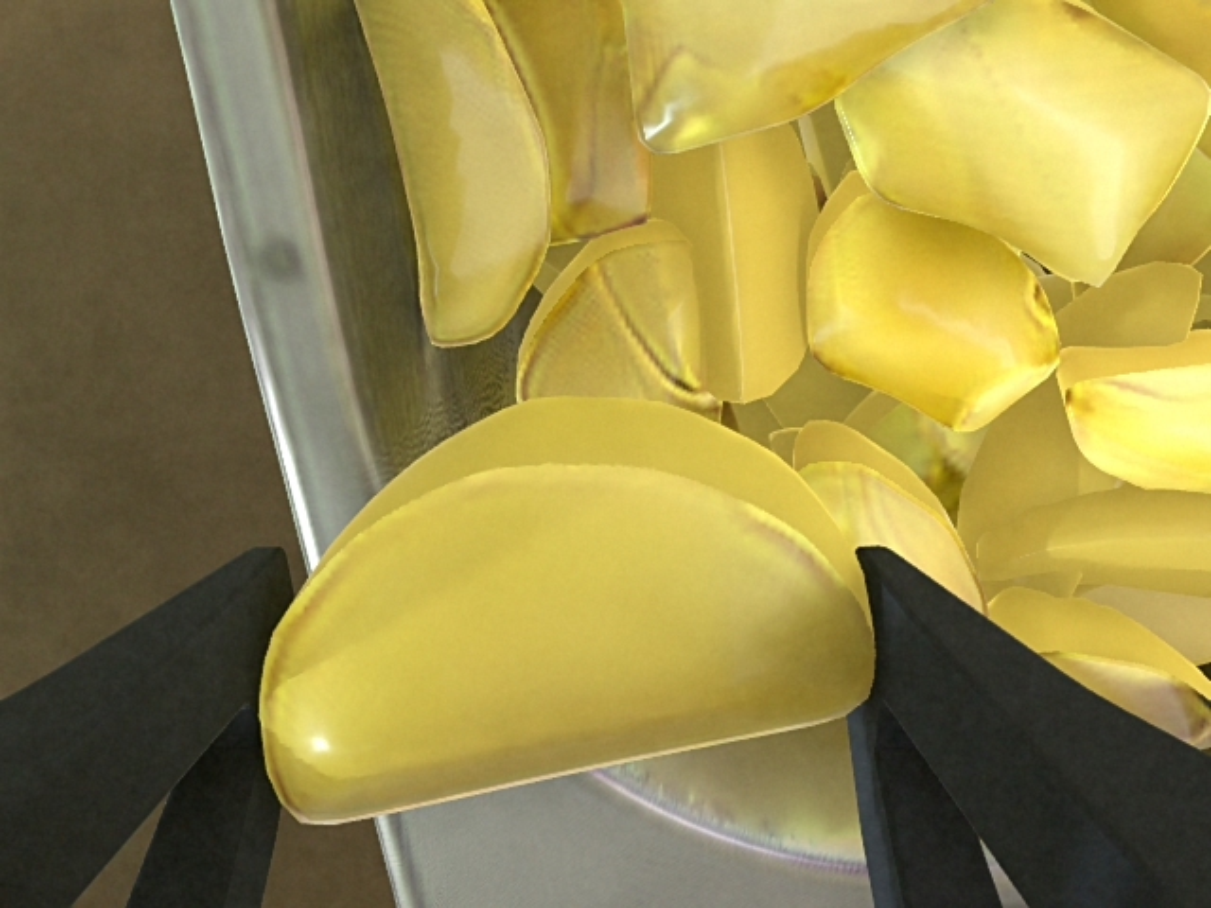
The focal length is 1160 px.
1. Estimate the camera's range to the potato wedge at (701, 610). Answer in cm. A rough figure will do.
In camera coordinates, the potato wedge at (701, 610) has a depth of 9 cm.
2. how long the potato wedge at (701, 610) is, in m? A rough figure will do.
The span of the potato wedge at (701, 610) along its longest direction is 0.05 m.
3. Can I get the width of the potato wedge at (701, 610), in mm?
Measured across, the potato wedge at (701, 610) comes to 32 mm.
